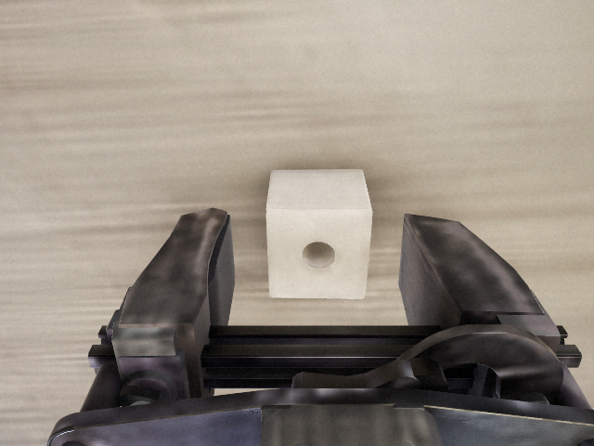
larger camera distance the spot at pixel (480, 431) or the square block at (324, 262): square block at (324, 262)
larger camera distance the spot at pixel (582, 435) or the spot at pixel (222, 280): spot at pixel (222, 280)
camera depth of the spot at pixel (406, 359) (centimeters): 9.3
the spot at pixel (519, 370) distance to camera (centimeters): 9.4
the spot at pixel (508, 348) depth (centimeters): 9.1
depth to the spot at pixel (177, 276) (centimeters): 11.1
